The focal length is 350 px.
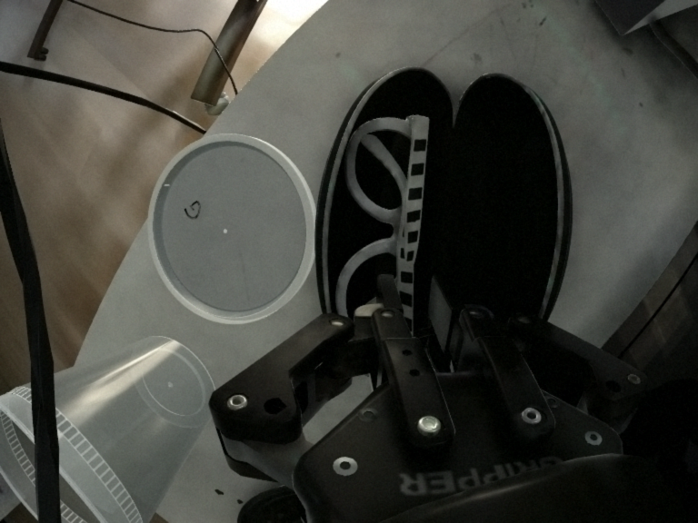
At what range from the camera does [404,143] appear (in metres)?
0.17

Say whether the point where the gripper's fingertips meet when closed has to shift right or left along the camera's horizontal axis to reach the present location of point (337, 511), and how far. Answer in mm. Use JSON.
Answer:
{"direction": "left", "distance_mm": 33}

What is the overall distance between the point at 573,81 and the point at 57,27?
1.64m

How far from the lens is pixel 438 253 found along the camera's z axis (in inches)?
7.11

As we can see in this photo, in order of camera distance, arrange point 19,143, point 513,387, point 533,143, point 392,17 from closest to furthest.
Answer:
1. point 513,387
2. point 533,143
3. point 392,17
4. point 19,143

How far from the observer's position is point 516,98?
145 mm

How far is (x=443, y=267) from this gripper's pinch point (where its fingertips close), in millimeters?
26

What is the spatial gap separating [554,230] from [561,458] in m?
0.11

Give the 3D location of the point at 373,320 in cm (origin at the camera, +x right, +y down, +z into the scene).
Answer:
(0.8, 2.0, 11.9)

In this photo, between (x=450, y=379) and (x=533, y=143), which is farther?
(x=533, y=143)

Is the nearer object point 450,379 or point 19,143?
point 450,379

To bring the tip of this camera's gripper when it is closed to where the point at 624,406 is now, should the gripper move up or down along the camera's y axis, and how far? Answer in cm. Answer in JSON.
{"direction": "down", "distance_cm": 2.7}

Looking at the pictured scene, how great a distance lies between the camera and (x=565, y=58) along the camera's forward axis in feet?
0.54

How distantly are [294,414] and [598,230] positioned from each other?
0.21 meters

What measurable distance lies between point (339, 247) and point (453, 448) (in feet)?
0.41

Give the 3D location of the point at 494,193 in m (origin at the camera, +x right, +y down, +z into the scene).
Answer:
(0.079, -0.037, 0.173)

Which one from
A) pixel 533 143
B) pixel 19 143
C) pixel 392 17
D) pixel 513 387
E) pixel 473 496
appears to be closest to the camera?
pixel 473 496

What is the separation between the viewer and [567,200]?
0.372 ft

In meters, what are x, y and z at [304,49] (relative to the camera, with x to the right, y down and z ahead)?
(-0.027, -0.128, 0.182)

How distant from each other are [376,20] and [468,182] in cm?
11.4

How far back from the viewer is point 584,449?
0.06 meters

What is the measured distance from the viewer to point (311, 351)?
0.10 m

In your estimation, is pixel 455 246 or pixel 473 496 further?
pixel 455 246

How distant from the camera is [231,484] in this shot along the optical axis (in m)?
0.25

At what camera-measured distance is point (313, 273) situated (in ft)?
0.67

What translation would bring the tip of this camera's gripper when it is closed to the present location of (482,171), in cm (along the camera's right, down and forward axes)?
(4.1, -6.4, 0.4)

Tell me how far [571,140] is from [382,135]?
0.394 feet
